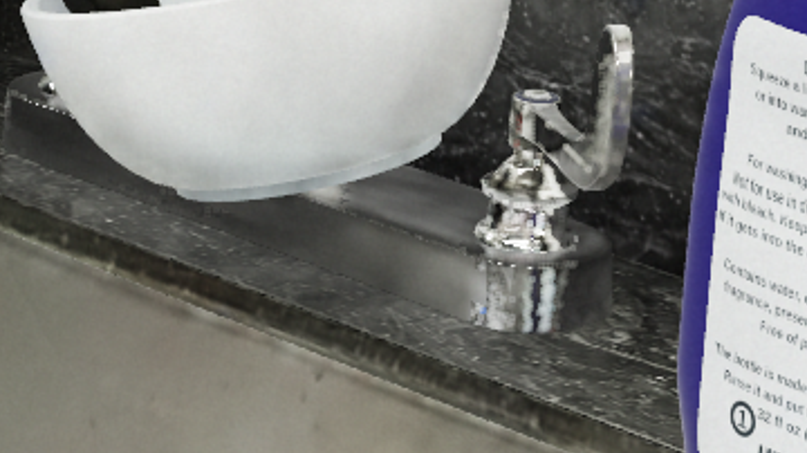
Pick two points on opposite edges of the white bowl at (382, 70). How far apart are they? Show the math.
Actual size ≈ 10.6 cm
Edges: (62, 102), (508, 13)
Apparent size = sqrt((508 - 62)^2 + (102 - 13)^2) = 455 px
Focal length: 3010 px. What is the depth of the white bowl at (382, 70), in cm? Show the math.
Depth = focal length * actual size / apparent size = 3010 * 10.6 / 455 = 70.1 cm
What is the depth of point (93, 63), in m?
0.686
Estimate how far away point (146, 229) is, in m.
0.971
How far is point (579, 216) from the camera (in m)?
0.984
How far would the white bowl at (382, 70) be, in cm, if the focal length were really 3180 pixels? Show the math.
Depth = focal length * actual size / apparent size = 3180 * 10.6 / 455 = 74.1 cm
